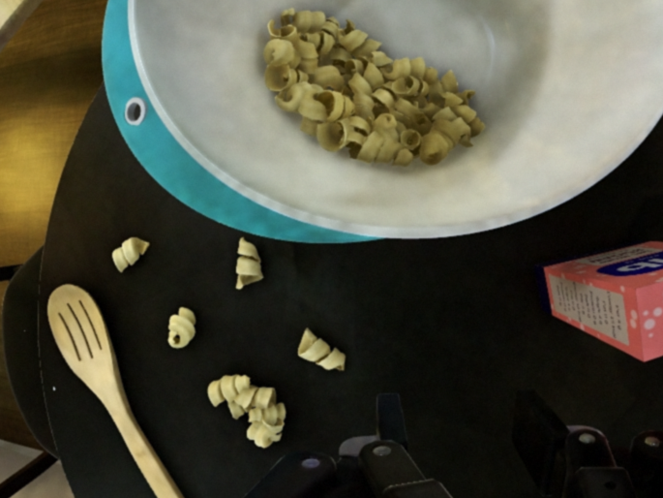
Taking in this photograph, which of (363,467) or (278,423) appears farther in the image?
(278,423)

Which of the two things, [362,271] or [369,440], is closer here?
[369,440]

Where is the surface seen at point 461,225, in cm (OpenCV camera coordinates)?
(5.4, -1.0, 19.4)

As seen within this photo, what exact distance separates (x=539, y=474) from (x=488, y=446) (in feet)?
0.84

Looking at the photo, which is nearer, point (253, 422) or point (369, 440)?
point (369, 440)

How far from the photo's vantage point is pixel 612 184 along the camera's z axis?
1.101 ft

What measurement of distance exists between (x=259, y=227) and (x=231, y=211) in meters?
0.01

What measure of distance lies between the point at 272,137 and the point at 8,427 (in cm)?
157.7

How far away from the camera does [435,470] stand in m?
0.36

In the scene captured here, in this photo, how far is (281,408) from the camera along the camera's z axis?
362 millimetres

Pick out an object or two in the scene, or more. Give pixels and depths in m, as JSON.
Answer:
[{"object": "wooden spatula", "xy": [100, 364], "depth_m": 0.377}]

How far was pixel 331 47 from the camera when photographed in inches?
12.81

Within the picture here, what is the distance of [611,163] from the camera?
18.4 centimetres

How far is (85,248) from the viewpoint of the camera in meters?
0.39

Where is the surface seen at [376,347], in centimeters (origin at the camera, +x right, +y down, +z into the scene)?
(3.5, 7.5, 36.0)

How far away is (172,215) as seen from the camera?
37.4 centimetres

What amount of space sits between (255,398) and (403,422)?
24.2 centimetres

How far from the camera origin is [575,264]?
0.980ft
